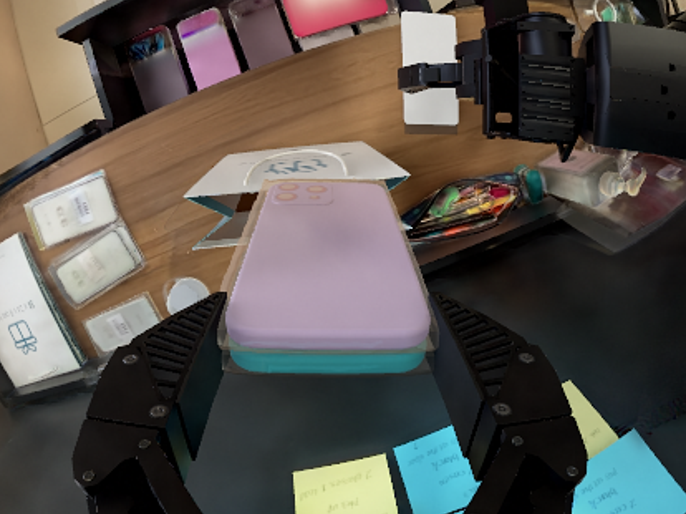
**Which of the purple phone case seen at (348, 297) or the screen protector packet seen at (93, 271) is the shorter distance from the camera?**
purple phone case

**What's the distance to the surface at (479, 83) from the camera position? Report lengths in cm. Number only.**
32.3

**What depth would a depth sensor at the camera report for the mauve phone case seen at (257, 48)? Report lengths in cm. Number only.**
59.3

